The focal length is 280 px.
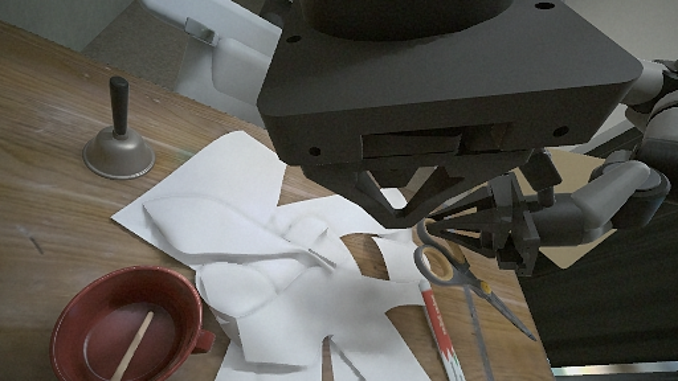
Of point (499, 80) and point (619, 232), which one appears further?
point (619, 232)

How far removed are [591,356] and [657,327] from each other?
0.314 meters

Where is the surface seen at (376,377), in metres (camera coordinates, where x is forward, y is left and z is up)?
(0.367, -0.050, -0.246)

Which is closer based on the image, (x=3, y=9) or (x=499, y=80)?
(x=499, y=80)

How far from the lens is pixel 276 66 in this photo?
6.1 cm

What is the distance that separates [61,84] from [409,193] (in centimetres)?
62.0

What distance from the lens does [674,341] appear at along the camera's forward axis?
47.94 inches

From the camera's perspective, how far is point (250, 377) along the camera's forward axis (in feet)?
0.998

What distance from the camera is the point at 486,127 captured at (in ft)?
0.223

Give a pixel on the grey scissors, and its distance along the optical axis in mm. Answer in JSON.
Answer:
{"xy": [453, 278], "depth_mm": 301}

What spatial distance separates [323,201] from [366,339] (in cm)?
22.4

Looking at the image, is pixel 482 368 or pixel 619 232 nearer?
pixel 482 368

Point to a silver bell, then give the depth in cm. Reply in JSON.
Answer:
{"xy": [107, 156], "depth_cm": 32.3}

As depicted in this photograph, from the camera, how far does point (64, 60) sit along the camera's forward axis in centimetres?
38.3

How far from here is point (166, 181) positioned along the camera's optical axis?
36.6 cm

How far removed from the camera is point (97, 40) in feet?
4.716

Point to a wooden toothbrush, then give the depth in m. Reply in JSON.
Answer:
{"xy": [115, 377], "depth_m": 0.193}

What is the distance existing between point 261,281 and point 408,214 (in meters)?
0.274

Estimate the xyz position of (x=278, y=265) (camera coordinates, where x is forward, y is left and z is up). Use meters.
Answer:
(0.389, 0.084, -0.104)

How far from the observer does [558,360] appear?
4.929 ft

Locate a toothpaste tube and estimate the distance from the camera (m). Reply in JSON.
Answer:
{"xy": [450, 367], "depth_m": 0.446}
